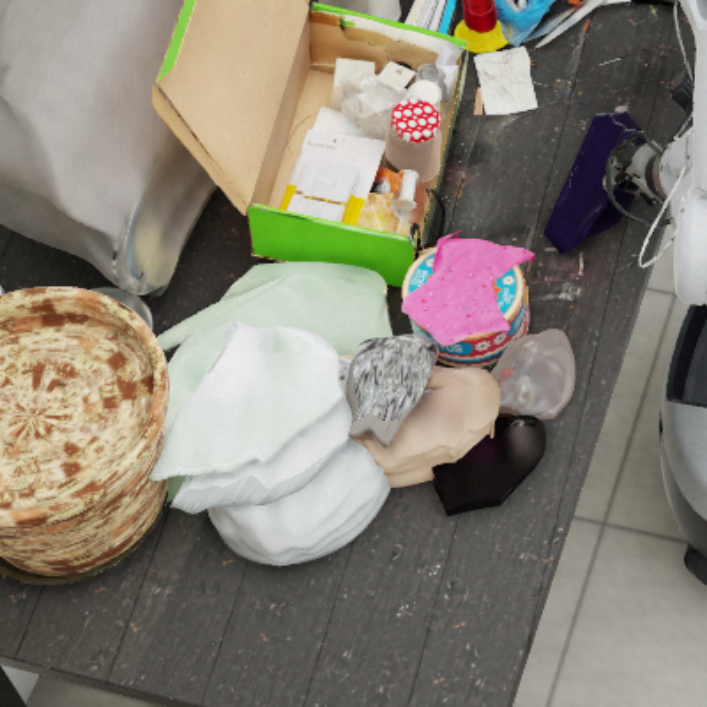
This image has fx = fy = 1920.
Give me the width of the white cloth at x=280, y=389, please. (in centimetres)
16 centimetres
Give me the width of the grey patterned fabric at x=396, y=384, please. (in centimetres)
8 centimetres
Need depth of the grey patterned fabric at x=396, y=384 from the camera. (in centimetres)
207 centimetres
